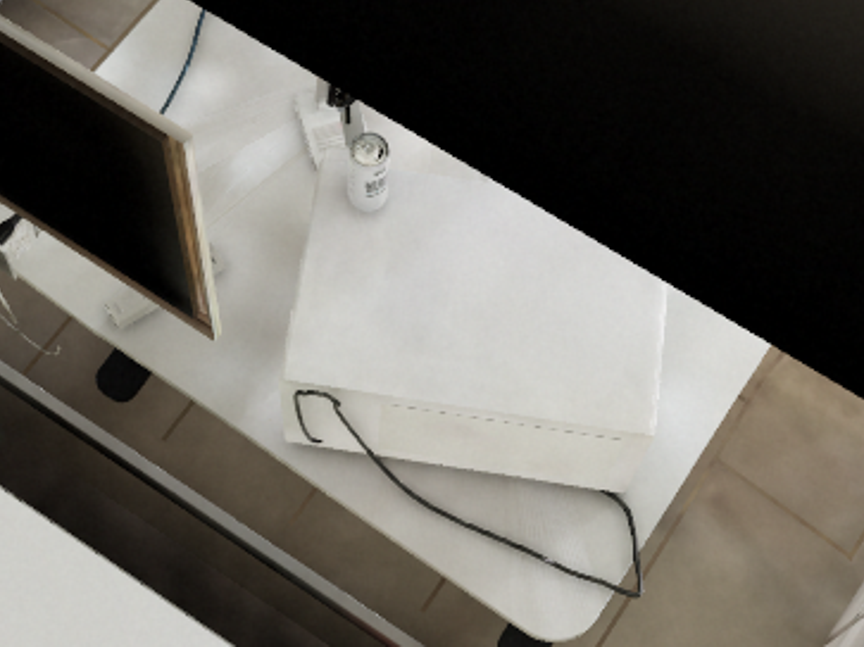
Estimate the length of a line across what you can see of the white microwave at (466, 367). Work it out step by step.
Physical span ≈ 53.4 cm
Opposite edges: (288, 325), (656, 412)
Apparent span = sqrt((656 - 288)^2 + (412 - 325)^2) = 378 px
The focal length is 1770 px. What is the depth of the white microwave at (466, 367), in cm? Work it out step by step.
Distance = focal length * physical span / apparent span = 1770 * 53.4 / 378 = 250.0 cm
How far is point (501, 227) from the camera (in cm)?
259.4
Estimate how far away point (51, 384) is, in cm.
358.8
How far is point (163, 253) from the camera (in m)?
2.157
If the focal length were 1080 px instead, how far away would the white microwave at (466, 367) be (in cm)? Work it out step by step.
Distance = focal length * physical span / apparent span = 1080 * 53.4 / 378 = 152.6 cm
